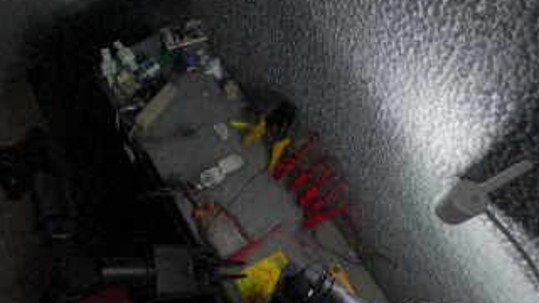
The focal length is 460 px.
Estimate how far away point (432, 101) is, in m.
0.595
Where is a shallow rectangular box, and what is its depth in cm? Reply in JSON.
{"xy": [187, 34], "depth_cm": 132.0}
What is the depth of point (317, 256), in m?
1.076
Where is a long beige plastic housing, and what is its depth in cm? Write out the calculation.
Location: (159, 103)
Edges: (136, 126), (175, 87)
Size in the image = √((175 - 136)² + (126 - 87)²) = 55 px
Actual size ≈ 14.1 cm
Depth = focal length · actual size / size in the image = 460 · 14.1 / 55 = 117.9 cm
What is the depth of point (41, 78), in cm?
169.1
